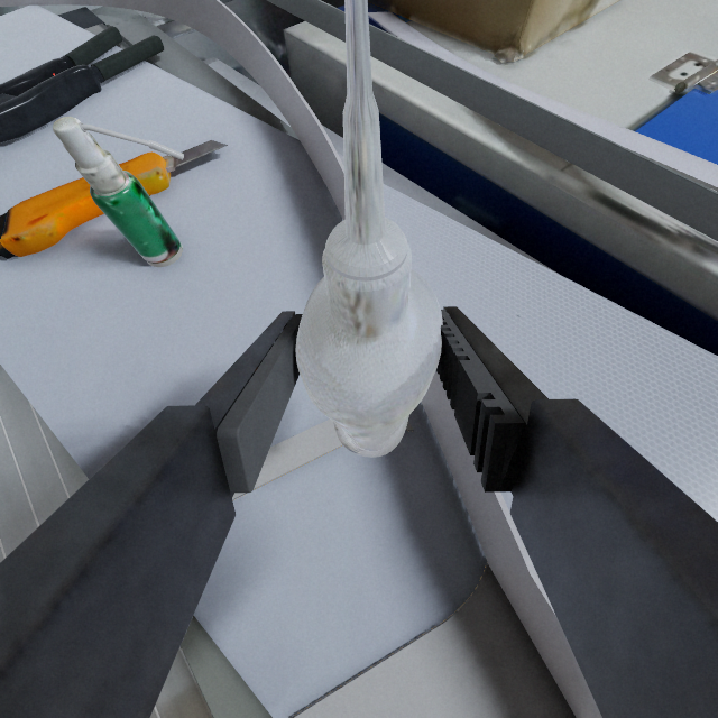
The left/right displacement of the orange utility knife at pixel (35, 220) relative to the tool tip is 10.3in to the left.
To land the fingertips on the green bottle at pixel (106, 186), translate the gripper 6.3in to the left, 1.6in up and 5.4in forward.
In the wrist camera image, pointing straight at the orange utility knife at pixel (35, 220) requires the gripper to move up.
Projected onto the approach axis, the distance from the fingertips to the orange utility knife at pixel (35, 220) comes to 7.6in.
